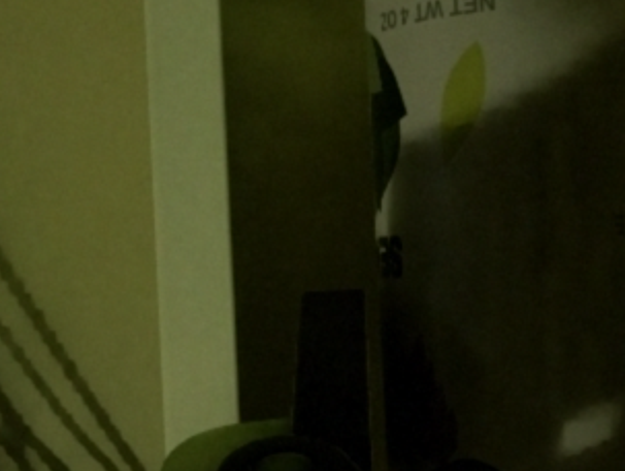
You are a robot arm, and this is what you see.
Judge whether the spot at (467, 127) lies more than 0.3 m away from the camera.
no
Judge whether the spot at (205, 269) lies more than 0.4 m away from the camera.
no
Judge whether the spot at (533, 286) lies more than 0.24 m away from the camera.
no
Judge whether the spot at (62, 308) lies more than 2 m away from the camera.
no
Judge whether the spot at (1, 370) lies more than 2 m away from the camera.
no
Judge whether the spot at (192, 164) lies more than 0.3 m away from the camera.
no
